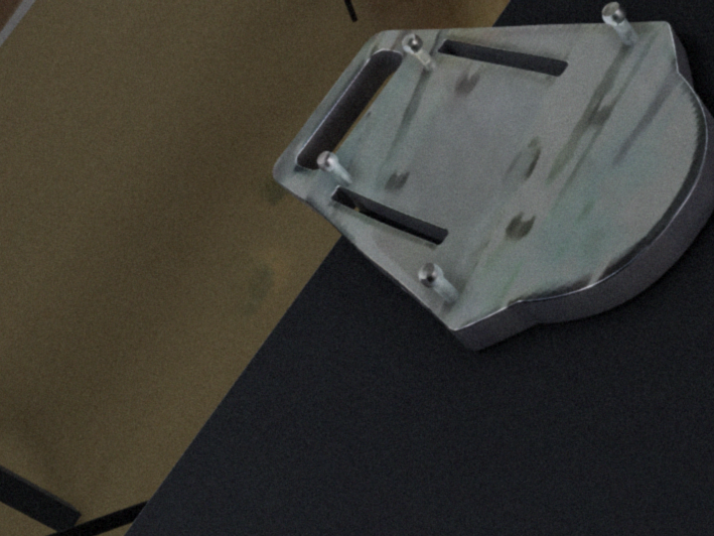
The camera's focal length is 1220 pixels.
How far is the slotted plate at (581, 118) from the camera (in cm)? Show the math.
Actual span ≈ 17.5 cm
Edge pixels: (402, 288), (633, 22)
Span in the image = sqrt((633 - 402)^2 + (288 - 22)^2) = 352 px
Distance = focal length * actual span / span in the image = 1220 * 17.5 / 352 = 60.7 cm
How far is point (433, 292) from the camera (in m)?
0.599
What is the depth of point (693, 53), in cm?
61.2
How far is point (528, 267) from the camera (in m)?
0.571
